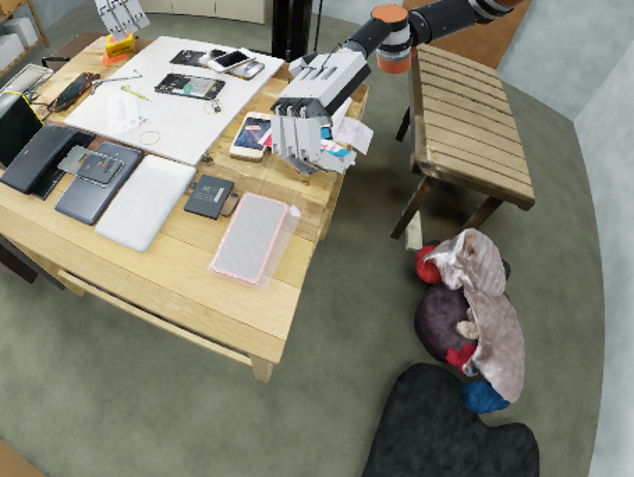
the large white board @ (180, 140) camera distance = 65 cm.
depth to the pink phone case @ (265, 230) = 57 cm.
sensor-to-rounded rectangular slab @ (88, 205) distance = 55 cm.
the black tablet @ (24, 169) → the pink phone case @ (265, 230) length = 56 cm.
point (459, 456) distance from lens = 94 cm.
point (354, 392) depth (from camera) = 117 cm.
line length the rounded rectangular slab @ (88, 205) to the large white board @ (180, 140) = 22 cm.
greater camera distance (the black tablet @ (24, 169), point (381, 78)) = Point (381, 78).
